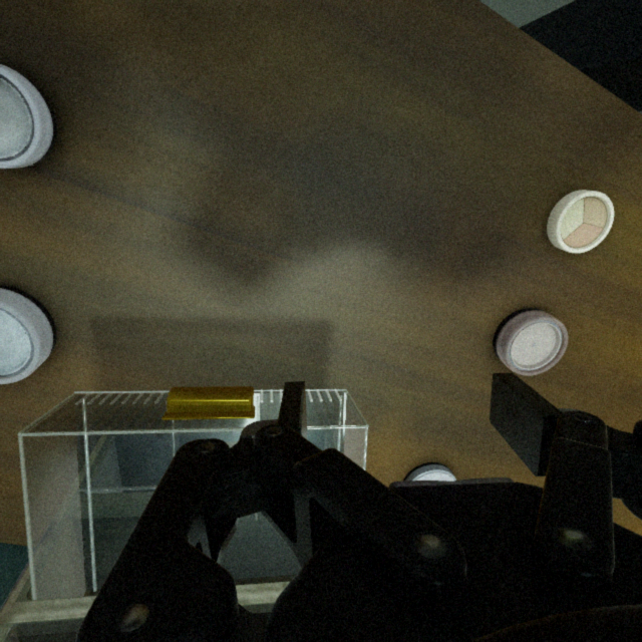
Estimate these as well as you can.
**Should the hand be moved left or right to match up with the spot at pixel (615, 108)?**
Right

**Should the hand be moved left or right to match up with the round lidded jar located at (516, 345)?**
Right

**Should the hand be moved left or right to match up with the spot at pixel (565, 359)?**
Right

**Should the hand be moved left or right to match up with the spot at pixel (223, 171)?**
Left

